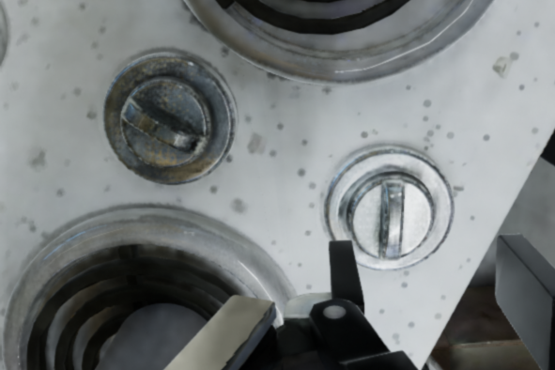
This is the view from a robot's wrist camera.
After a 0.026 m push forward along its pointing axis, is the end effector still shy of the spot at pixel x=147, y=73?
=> Yes.
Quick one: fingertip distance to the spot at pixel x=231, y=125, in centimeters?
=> I'd put it at 9.2 cm.
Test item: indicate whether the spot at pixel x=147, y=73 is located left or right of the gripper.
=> Left, that's it.
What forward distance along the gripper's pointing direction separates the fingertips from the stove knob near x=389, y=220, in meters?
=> Roughly 0.044 m ahead of the tips.
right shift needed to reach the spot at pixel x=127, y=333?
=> No.
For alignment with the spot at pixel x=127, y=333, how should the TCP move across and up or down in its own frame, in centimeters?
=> It's 10.1 cm to the left and 4.5 cm down in the gripper's frame.
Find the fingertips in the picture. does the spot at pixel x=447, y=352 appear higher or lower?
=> The spot at pixel x=447, y=352 is lower in the picture.
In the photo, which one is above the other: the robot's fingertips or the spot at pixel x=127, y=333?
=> In the photo, the robot's fingertips are above the spot at pixel x=127, y=333.
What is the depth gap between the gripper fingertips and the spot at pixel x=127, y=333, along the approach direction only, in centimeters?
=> 2.9 cm in the pointing direction.
